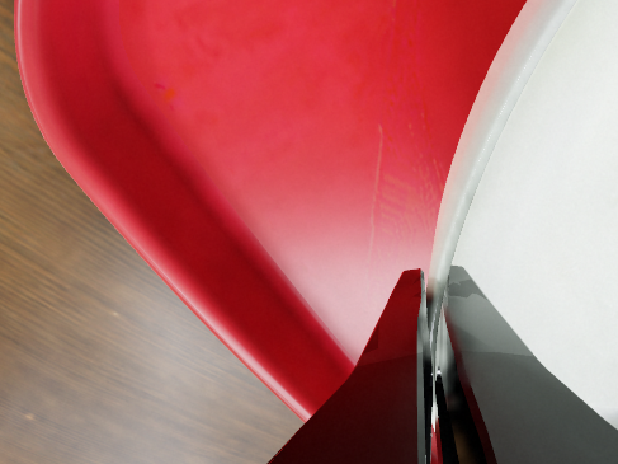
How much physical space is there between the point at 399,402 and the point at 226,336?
94mm

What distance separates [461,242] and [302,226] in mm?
53

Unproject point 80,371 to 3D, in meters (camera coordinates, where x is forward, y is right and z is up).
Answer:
(0.172, -0.069, -0.041)

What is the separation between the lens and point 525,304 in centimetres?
11.1

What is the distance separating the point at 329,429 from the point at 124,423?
16.0 cm

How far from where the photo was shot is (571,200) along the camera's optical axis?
0.098 m

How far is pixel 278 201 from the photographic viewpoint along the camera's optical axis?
0.139 metres

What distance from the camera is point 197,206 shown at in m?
0.134

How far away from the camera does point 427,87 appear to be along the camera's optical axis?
12.5 cm

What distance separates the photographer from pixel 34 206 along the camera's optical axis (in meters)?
0.138

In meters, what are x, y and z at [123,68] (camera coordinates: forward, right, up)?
(0.117, -0.038, 0.033)

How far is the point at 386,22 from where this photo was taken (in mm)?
116

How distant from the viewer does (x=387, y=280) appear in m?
0.155

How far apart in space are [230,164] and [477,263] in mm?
59

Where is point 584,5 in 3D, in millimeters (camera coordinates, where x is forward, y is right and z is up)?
(77, 39, 33)

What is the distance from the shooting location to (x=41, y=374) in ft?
0.563
